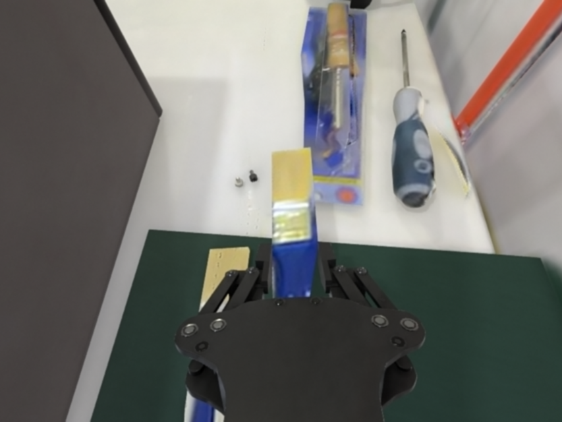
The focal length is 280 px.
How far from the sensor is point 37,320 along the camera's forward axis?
0.526 ft

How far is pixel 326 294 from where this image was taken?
21.0 centimetres

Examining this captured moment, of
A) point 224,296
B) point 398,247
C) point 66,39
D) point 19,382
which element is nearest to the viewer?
point 224,296

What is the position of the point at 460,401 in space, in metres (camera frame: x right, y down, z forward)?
(0.114, 0.121, 0.178)

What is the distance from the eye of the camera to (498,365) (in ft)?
0.610

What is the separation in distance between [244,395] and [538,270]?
9.69 inches

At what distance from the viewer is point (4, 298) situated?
142mm

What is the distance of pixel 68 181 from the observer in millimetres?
178

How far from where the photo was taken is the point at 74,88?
0.181m

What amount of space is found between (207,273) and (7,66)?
156 mm

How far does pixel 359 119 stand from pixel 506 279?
185mm

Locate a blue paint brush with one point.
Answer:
(288, 169)

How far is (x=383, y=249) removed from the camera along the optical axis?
0.734 ft

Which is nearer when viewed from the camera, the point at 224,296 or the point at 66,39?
the point at 224,296

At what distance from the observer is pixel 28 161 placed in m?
0.152

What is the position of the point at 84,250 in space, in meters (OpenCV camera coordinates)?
(-0.131, 0.027, 0.193)

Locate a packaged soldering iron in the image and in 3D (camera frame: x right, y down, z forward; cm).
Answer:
(341, 167), at (5.6, -4.0, 25.8)

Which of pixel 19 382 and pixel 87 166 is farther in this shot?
pixel 87 166

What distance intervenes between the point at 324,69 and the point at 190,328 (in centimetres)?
27.6

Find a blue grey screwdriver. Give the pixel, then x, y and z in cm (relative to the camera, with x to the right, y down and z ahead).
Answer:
(406, 164), at (10.0, -3.7, 22.5)
